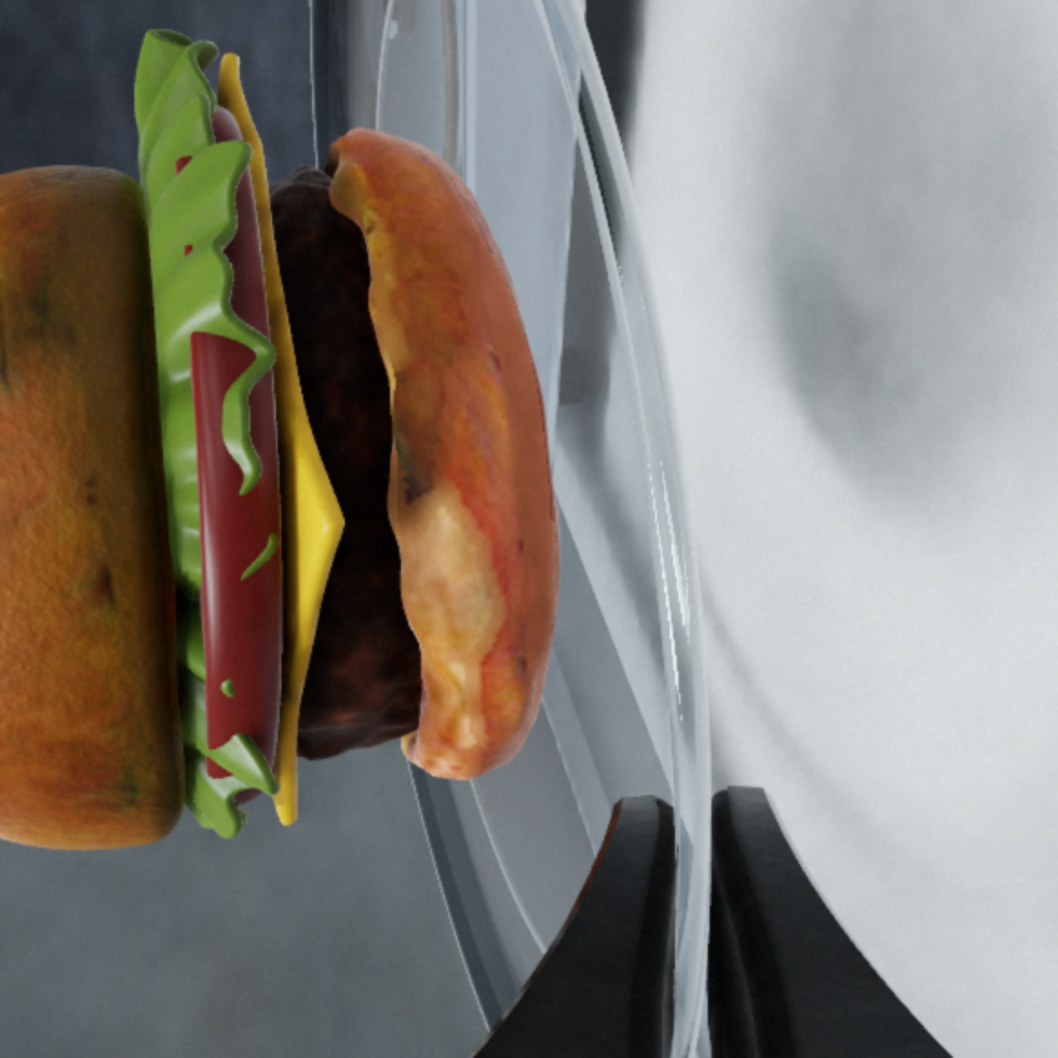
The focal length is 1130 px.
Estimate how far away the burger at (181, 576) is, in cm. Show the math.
Real span ≈ 9.0 cm
Edges: (130, 176), (214, 828)
Span in the image = √((214 - 130)² + (828 - 176)²) = 657 px
Depth = focal length · real span / span in the image = 1130 · 9.0 / 657 = 15.5 cm
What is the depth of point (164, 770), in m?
0.148
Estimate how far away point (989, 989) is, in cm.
24.0
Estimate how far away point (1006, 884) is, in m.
0.228
